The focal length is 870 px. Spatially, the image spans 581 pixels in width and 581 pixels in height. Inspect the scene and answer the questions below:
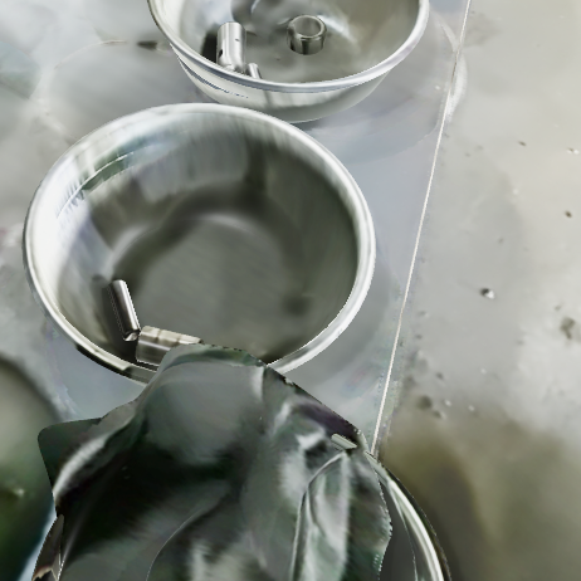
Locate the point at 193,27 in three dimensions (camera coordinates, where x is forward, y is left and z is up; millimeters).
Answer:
(740, 82, 222)

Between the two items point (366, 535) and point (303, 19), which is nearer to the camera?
point (366, 535)

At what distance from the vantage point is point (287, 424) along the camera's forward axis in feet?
1.554

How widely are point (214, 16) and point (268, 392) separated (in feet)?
1.328

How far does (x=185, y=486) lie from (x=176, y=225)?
24.1cm

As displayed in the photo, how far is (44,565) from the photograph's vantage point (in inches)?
16.84

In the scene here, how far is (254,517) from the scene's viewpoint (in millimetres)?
450

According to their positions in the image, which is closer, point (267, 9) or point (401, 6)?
point (401, 6)

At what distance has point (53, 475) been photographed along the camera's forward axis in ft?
1.471

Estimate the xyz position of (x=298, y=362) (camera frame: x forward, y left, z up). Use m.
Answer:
(0.499, -0.005, -0.041)

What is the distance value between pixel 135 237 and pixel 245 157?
0.098 m

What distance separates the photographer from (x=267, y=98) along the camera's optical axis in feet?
2.112

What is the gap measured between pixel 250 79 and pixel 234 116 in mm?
39

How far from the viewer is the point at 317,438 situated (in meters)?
0.476

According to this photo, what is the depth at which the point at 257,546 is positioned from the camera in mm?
444

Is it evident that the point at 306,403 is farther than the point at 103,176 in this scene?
No

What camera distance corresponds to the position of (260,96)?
64.2cm

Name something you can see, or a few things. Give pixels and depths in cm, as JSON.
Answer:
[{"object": "grey rag", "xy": [274, 553], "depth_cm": 44.3}, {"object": "gudgeon pin", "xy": [121, 291], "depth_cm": 59.2}, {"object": "bearing", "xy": [317, 42], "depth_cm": 74.3}]
